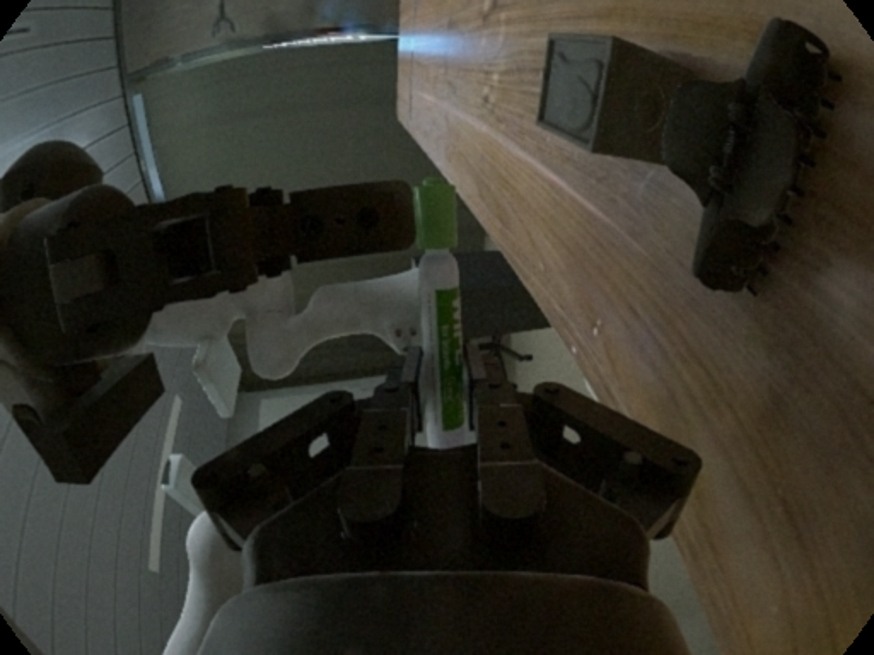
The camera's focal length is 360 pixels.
how much do we shift the wrist sideways to center the fingers on the dark gray block at x=589, y=106
Answer:
Right: 62 millimetres.
I want to point straight at the dark gray block at x=589, y=106. In my camera view, up or down?
Answer:
Up.
Give the depth of the dark gray block at x=589, y=106 relative to the camera.
Answer:
About 123 millimetres.
